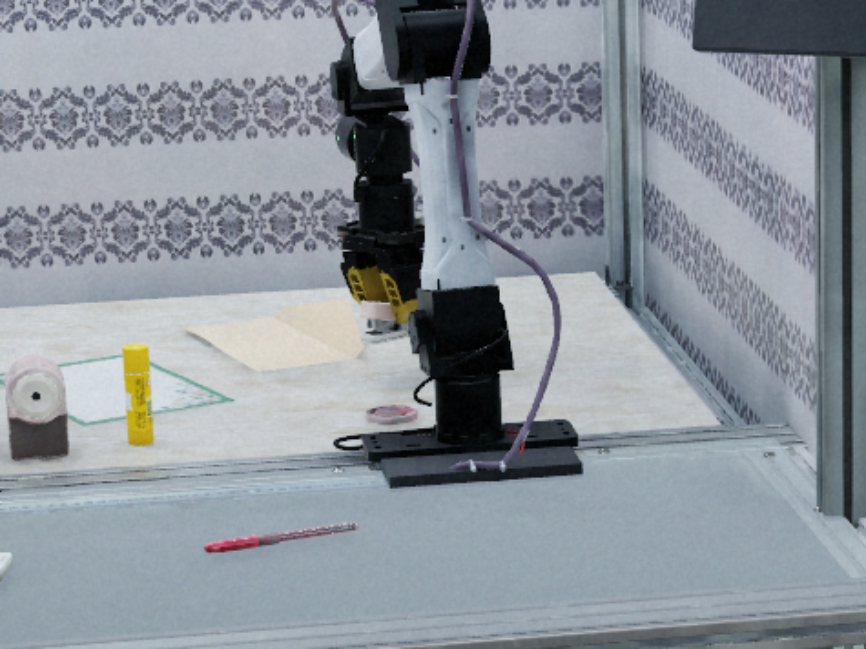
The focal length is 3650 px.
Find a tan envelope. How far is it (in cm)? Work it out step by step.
Position in the image: (263, 347)
Edges: (217, 347), (357, 327)
Size in the image = √((357 − 217)² + (347 − 327)²) = 141 px
Real size ≈ 15.0 cm
Distance from the camera = focal length × real size ÷ size in the image = 3650 × 15.0 ÷ 141 = 388.3 cm
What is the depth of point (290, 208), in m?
4.17
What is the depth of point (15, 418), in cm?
345.8
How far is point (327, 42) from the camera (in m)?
4.13
